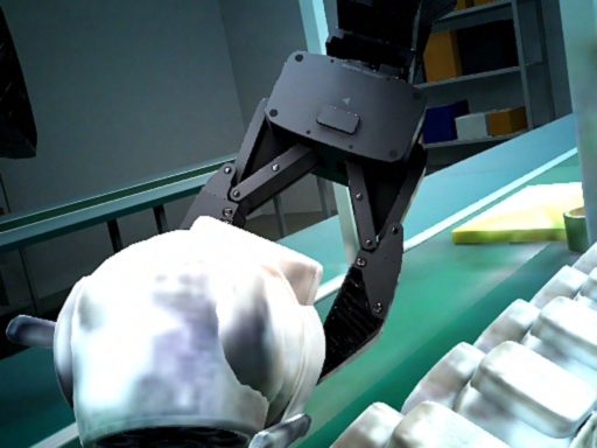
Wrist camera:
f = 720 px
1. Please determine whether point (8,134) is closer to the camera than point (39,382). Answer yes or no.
Yes.
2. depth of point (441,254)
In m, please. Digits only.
1.304
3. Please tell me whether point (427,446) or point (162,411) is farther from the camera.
point (427,446)
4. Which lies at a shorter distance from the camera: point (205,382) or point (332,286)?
point (205,382)
